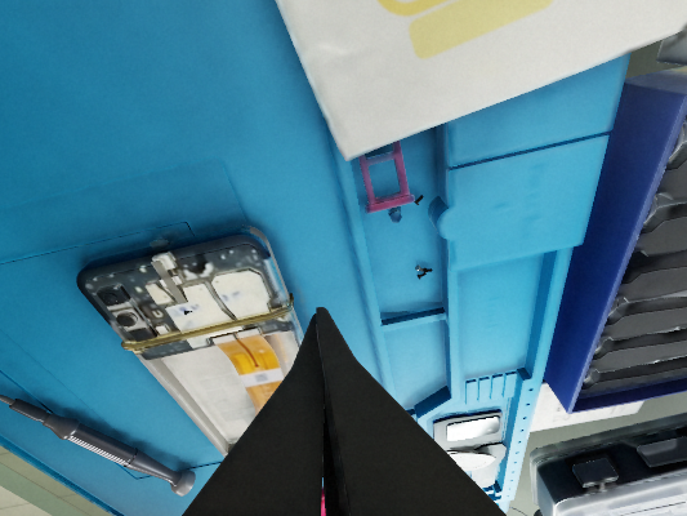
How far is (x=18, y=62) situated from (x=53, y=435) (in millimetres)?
199

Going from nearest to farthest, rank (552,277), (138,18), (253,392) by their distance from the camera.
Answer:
1. (138,18)
2. (552,277)
3. (253,392)

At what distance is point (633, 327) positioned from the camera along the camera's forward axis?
157 mm

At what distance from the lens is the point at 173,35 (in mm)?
95

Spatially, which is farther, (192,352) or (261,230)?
(192,352)

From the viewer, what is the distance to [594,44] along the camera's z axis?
0.280ft

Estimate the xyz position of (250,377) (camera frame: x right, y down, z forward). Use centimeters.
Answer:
(-4.6, 5.9, 16.9)

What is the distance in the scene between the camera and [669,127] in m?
0.099

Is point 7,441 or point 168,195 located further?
point 7,441

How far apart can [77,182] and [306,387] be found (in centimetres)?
10.7

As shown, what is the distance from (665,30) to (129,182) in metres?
0.159

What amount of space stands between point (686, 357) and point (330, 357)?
21.7 centimetres

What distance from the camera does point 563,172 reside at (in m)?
0.117

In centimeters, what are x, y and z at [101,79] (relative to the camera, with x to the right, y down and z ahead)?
(-7.0, -5.2, 9.9)

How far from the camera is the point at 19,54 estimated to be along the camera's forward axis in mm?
94

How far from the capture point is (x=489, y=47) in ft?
0.277

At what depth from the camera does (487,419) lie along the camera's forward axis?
0.720ft
